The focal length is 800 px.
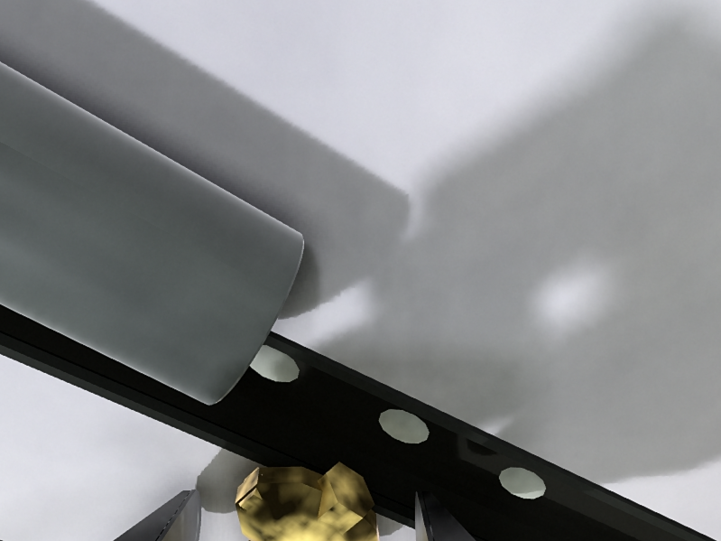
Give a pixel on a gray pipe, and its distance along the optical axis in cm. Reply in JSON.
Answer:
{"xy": [91, 259], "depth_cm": 7.6}

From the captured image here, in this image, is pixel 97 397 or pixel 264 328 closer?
pixel 264 328

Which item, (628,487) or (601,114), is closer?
(601,114)

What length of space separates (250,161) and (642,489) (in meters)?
0.076

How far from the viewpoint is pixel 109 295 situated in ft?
0.254

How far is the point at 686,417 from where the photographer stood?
0.113 m

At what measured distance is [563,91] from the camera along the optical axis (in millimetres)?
90

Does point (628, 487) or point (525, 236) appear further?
point (628, 487)

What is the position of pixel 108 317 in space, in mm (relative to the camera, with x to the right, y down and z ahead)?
(-25, 5, 79)

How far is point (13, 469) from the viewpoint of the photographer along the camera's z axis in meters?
0.118

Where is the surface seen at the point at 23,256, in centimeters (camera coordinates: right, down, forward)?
(-3.2, -0.1, 7.5)

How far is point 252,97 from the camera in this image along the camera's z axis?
0.090 meters

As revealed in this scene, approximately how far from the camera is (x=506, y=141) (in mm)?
93

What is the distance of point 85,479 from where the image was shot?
119 mm

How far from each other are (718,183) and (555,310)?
2.5 cm

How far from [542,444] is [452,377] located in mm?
18

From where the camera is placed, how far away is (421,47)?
87mm
